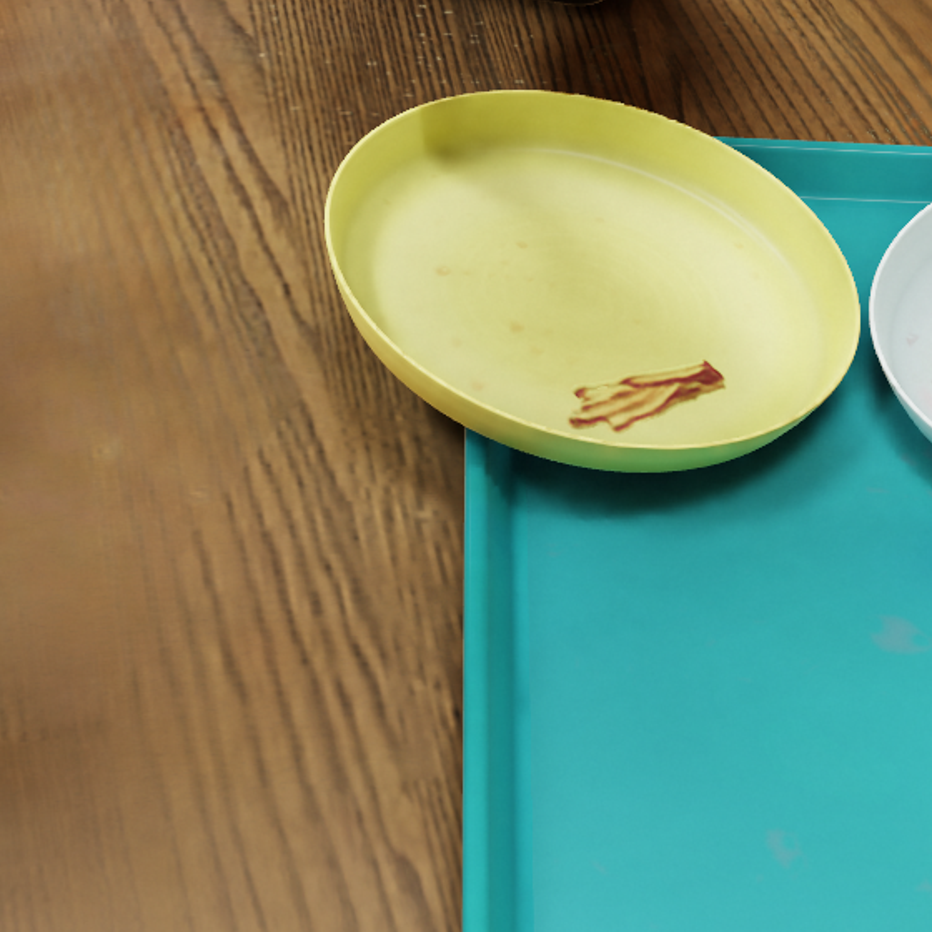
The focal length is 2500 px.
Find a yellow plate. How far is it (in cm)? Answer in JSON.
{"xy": [490, 298], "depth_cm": 84.2}
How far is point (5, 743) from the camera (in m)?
0.718
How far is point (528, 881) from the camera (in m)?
0.696
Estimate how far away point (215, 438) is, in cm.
81.5
